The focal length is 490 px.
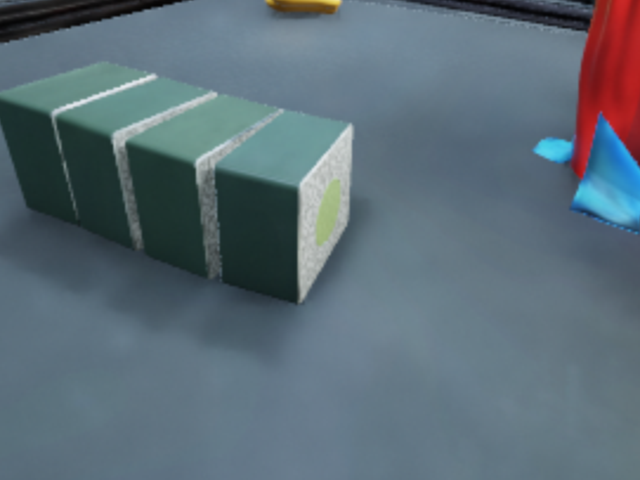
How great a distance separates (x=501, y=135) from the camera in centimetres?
21.3

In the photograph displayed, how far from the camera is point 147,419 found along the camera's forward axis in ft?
0.368

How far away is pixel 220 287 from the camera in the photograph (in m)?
0.140

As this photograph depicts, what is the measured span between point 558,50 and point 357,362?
0.326m

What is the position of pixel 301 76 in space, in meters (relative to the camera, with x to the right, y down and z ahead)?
(-0.007, -0.094, 0.264)

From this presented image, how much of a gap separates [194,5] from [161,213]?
1.017 ft

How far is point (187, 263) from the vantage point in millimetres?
140

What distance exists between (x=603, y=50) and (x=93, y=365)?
175 mm

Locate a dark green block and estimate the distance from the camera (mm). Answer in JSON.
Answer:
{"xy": [286, 249], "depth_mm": 122}

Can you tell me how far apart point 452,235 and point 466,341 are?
0.139ft

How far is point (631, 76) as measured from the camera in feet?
0.463

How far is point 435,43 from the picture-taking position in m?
0.329

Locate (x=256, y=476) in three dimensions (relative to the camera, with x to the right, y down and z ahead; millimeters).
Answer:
(-9, 41, 103)

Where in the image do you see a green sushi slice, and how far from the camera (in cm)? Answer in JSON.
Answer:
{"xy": [90, 169], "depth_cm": 13.8}

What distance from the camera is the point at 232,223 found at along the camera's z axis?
12.4 cm

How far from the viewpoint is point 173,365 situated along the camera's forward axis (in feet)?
0.399
